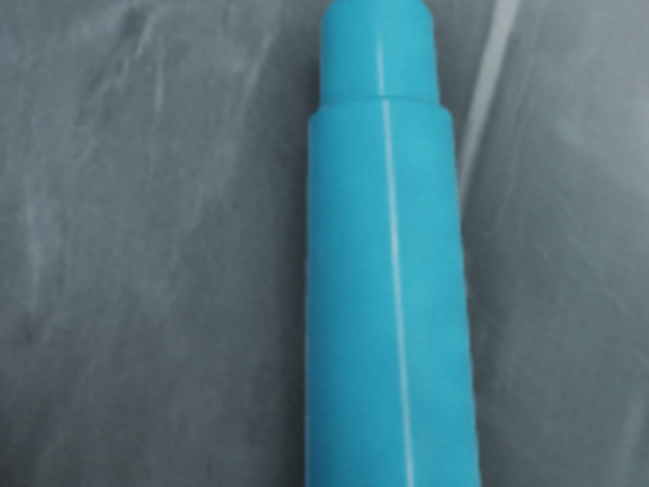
<question>Distance of the blue toy microphone at (387, 225) from the lens? (in centimeters)</question>
<answer>15.3 centimeters</answer>
<question>Distance of the point at (375, 91) from the lens? (in centimeters)</question>
<answer>16.0 centimeters</answer>
<question>Distance of the point at (300, 10) from the lens? (in centimeters)</question>
<answer>19.4 centimeters</answer>
<question>Distance of the point at (168, 431) from the lens? (in centimeters)</question>
<answer>19.1 centimeters</answer>
